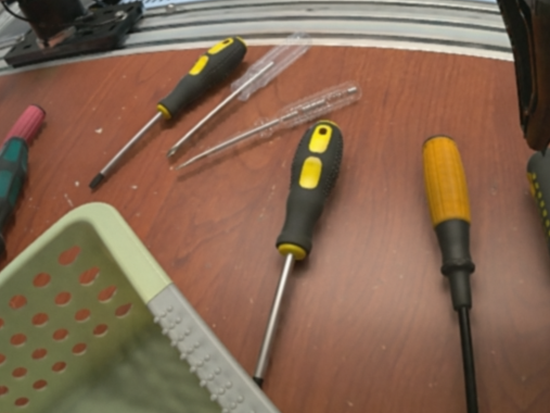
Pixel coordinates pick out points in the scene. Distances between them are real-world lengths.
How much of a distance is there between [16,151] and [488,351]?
36.0 cm

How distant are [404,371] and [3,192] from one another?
0.995ft

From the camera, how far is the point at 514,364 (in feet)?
0.575

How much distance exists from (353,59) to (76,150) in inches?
8.93

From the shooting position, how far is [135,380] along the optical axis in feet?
0.700

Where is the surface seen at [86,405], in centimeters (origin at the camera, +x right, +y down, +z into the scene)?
(-10.1, 9.8, 21.1)

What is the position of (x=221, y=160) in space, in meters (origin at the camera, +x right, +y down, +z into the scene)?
(-0.034, -0.030, 0.299)

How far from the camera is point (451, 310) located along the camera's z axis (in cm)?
19.9

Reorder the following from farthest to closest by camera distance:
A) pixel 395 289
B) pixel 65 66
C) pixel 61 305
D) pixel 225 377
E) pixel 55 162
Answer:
1. pixel 65 66
2. pixel 55 162
3. pixel 395 289
4. pixel 61 305
5. pixel 225 377

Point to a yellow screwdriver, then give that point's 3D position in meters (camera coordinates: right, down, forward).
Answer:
(450, 208), at (0.084, -0.001, 0.211)

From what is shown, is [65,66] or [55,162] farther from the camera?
[65,66]

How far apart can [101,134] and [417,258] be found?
0.869ft

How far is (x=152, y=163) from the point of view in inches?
12.41

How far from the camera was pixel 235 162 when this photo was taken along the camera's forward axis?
0.964ft

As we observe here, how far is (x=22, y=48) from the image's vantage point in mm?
503

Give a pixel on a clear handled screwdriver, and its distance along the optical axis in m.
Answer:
[292, 46], 0.335 m

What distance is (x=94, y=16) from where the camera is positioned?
0.448m

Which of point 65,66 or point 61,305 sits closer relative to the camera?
point 61,305

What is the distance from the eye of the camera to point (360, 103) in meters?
0.302
